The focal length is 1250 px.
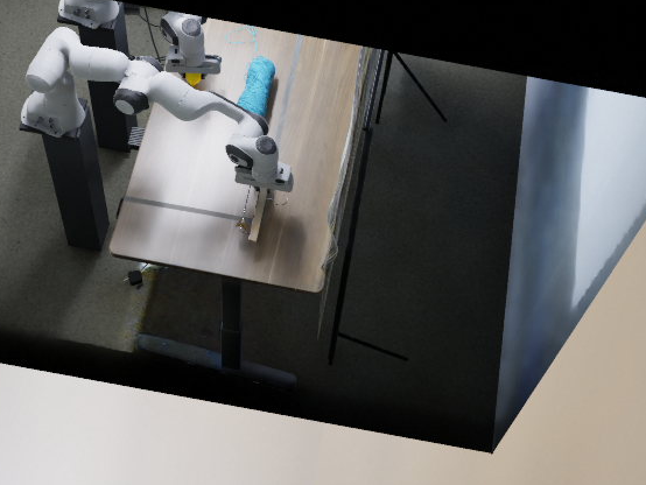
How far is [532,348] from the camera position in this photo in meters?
4.487

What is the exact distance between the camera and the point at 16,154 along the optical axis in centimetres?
544.0

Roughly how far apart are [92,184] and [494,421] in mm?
1841

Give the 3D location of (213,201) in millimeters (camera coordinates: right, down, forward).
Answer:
(-383, -145, 4385)

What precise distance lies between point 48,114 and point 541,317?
1.884m

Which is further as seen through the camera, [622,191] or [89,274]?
[89,274]

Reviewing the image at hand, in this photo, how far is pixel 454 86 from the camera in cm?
576.3

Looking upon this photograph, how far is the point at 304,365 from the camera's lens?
5.046 meters

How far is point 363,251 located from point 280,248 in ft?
3.464

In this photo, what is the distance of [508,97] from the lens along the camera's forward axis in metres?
5.754

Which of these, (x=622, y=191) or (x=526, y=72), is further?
(x=622, y=191)

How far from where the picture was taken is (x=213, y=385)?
4.981m

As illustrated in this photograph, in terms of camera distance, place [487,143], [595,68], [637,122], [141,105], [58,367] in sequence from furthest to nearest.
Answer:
[487,143]
[58,367]
[141,105]
[637,122]
[595,68]

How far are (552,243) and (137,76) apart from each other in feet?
5.191

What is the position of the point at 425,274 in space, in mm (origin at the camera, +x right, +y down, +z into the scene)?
(432, 136, 5281)

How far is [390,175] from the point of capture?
216.87 inches

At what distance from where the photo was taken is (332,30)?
9.139 feet
